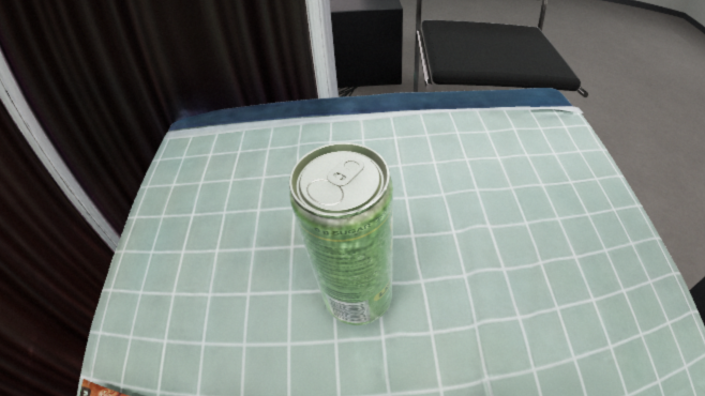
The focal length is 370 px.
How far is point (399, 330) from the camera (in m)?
0.28
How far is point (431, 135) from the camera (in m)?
0.44
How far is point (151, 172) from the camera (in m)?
0.40
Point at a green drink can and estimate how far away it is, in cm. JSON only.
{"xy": [331, 186], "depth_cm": 18.8}
